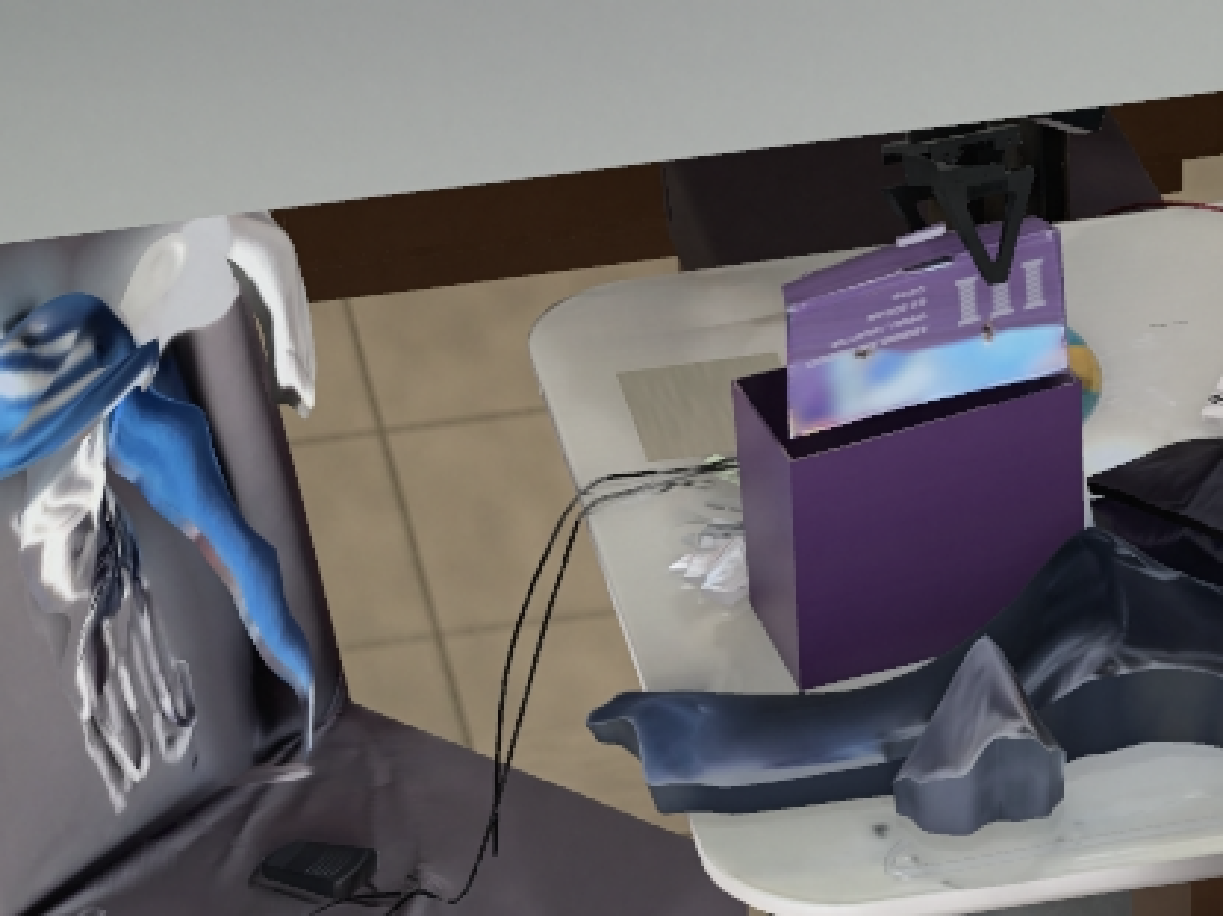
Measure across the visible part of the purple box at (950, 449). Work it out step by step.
Real size ~ 23.9 cm
Endpoints: (737, 468), (1080, 438)
Size in pixels = sqrt((1080 - 737)**2 + (468 - 438)**2) = 344 px
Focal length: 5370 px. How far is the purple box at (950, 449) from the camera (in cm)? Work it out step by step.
Distance = focal length * real size / size in pixels = 5370 * 23.9 / 344 = 373.1 cm
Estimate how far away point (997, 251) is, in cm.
360.4
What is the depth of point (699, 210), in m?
5.04
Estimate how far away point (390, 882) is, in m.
4.08
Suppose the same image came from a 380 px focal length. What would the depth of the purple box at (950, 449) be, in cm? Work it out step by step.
Distance = focal length * real size / size in pixels = 380 * 23.9 / 344 = 26.4 cm
